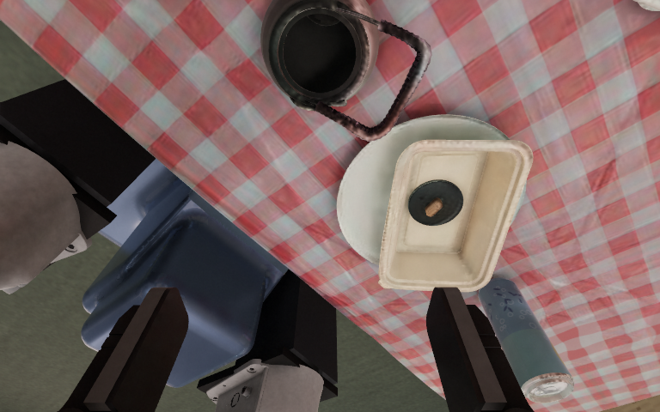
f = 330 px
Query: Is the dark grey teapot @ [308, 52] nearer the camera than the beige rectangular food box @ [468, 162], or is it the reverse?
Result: dark grey teapot
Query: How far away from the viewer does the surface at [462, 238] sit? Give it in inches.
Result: 15.4
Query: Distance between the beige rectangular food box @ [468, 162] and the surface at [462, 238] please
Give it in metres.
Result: 0.101
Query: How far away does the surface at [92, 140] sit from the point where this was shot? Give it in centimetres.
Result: 41.0
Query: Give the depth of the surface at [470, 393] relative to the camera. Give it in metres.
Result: 0.080
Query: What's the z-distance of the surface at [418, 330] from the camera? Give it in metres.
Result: 0.529
